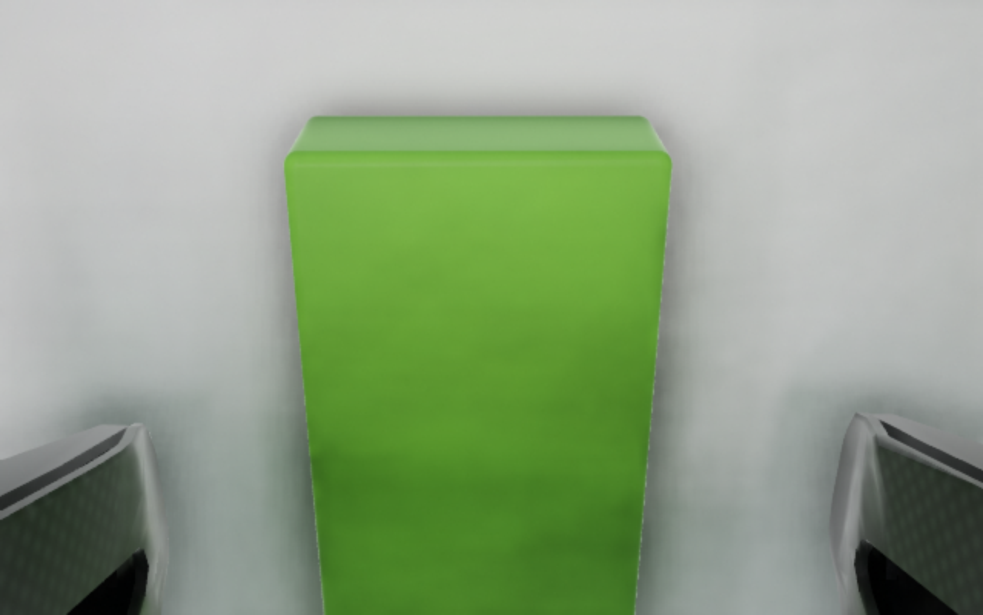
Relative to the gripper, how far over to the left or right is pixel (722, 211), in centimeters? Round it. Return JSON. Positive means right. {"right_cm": 2}
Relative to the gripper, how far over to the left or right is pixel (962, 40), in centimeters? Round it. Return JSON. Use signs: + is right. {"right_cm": 4}
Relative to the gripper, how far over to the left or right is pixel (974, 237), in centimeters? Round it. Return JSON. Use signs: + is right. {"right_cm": 4}
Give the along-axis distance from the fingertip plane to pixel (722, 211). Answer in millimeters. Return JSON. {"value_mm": 15}
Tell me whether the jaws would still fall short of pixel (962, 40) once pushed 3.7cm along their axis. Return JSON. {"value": false}
